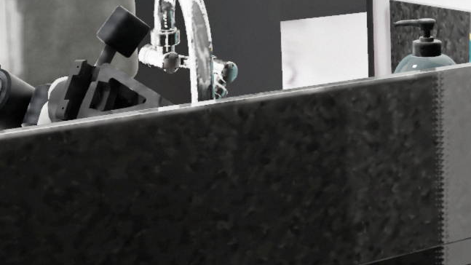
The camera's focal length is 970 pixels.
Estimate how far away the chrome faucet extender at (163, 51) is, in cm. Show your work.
Actual size ≈ 3.9 cm
Edges: (163, 29), (164, 71)
Size in the image = √((164 − 163)² + (71 − 29)²) = 42 px
Depth = focal length × actual size / size in the image = 970 × 3.9 / 42 = 90.1 cm
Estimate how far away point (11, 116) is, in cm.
107.5
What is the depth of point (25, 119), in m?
1.071
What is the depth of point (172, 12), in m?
0.878
